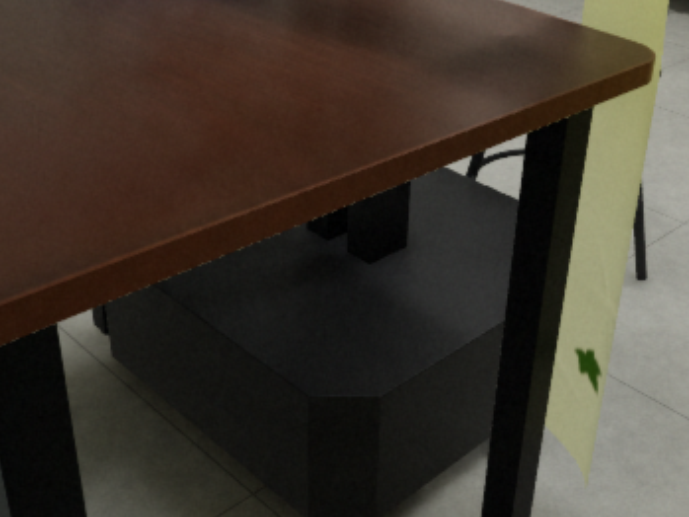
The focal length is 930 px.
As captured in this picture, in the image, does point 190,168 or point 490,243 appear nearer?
point 190,168

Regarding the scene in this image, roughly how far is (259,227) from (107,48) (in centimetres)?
27.3

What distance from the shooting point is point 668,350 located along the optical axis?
161.4 centimetres

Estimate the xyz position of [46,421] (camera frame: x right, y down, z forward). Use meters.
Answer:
(-0.154, 0.085, 0.511)

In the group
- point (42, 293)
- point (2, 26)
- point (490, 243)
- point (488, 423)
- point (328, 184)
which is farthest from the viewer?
point (490, 243)

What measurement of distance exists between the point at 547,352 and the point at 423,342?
1.150 ft

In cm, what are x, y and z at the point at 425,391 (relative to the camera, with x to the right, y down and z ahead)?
(10.6, 17.1, 119.8)

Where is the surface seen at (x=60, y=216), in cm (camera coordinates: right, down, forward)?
(-13.7, -2.1, 47.1)

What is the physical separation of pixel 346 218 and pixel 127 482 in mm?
494

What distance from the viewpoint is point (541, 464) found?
1371 millimetres

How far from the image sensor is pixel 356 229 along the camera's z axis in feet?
4.555

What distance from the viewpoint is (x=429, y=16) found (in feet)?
2.579

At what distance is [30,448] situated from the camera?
511 mm

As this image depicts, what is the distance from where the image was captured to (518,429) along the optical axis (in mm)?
924

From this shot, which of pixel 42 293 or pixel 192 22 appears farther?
pixel 192 22

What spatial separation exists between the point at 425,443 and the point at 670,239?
3.185 ft

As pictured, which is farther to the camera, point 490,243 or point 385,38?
point 490,243

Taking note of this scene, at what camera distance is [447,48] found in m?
0.714

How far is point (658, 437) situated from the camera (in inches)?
55.92

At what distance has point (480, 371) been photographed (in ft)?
4.195

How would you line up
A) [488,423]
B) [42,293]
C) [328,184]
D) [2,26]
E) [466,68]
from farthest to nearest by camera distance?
1. [488,423]
2. [2,26]
3. [466,68]
4. [328,184]
5. [42,293]

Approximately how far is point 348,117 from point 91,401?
3.399 feet

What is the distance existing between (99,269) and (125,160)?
0.113 m
